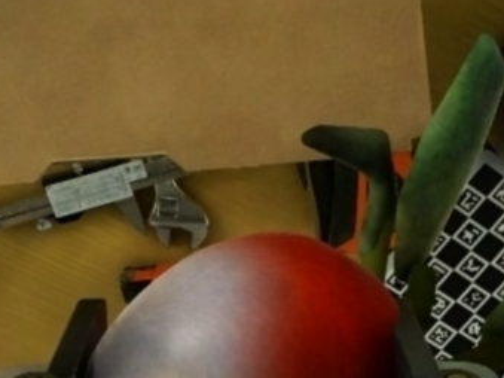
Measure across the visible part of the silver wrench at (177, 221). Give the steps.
True span ≈ 4.8 cm
Opposite edges: (155, 199), (200, 244)
Apparent span = √((200 − 155)² + (244 − 199)²) = 64 px
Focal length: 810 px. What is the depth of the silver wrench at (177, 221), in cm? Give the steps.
Depth = focal length × true span / apparent span = 810 × 4.8 / 64 = 60.8 cm
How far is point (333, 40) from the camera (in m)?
0.29
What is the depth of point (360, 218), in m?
0.55
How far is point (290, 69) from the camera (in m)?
0.29
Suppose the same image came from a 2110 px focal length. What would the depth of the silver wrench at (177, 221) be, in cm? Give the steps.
Depth = focal length × true span / apparent span = 2110 × 4.8 / 64 = 158.2 cm
